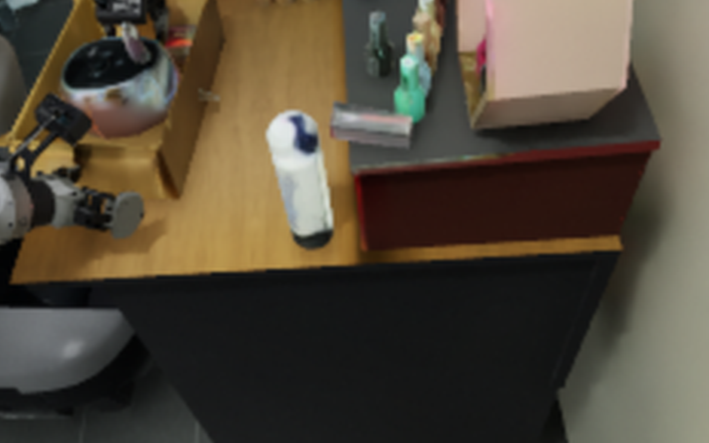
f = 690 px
Am I right that the point at (316, 340) is closer to the camera than the clear box at (340, 120), or not? no
For my depth test, please say which of the point at (456, 50) and the point at (542, 383) is the farther object. point at (542, 383)
Camera-to-tall white tube at (316, 218) range in cm? Number only. 81.7
At what distance from the camera does the point at (417, 25) appear in cm? Number only. 73.1
Please determine how far apart the tall white tube at (316, 218) and the clear box at (340, 120) are. Report lengths in cm. Number only. 13.7
